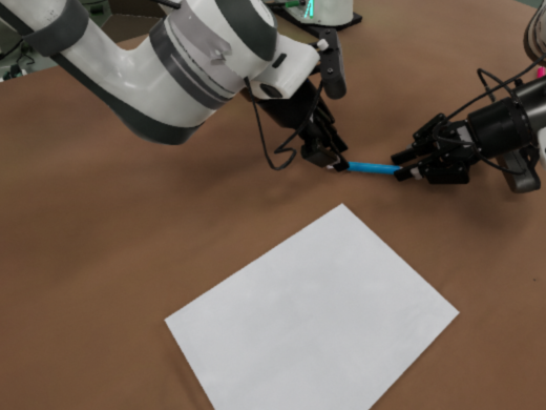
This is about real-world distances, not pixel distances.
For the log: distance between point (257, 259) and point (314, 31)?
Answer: Somewhere around 643 millimetres.
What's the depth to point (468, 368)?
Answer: That's 411 millimetres.
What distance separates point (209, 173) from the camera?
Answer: Maybe 565 millimetres.
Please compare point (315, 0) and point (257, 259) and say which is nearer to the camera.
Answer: Going with point (257, 259).
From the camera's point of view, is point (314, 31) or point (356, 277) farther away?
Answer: Looks like point (314, 31).
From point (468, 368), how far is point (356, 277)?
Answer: Estimated: 157 millimetres.
